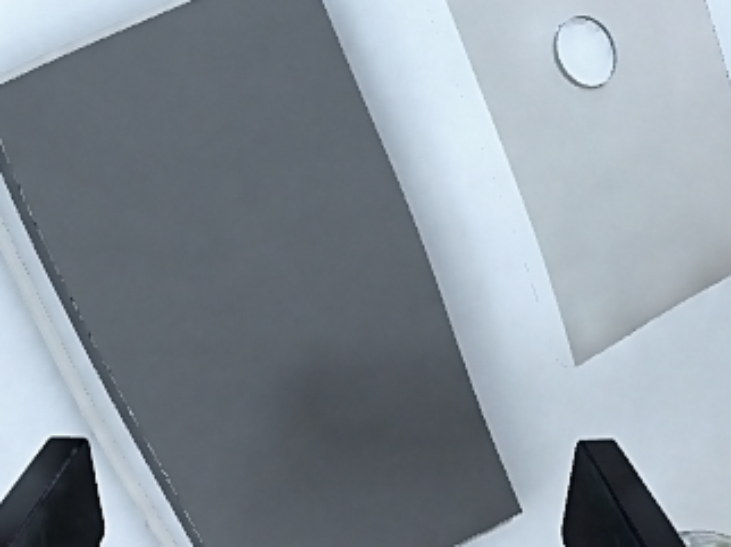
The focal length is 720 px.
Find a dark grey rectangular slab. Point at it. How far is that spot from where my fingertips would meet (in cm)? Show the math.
Where the fingertips would meet: at (332, 452), depth ≈ 13.3 cm
Dark grey rectangular slab: at (287, 423), depth ≈ 17.7 cm
Ahead = object depth - fingertip depth = 17.7 - 13.3 = 4.4 cm
Right of the fingertips ≈ -1.2 cm
Down from the fingertips ≈ 0.2 cm
Distance = √(ahead² + right² + down²) = √(4.4² + (-1.2)² + 0.2²) = 4.6 cm
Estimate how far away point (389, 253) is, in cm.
17.3
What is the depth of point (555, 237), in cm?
20.3
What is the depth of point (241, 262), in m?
0.168
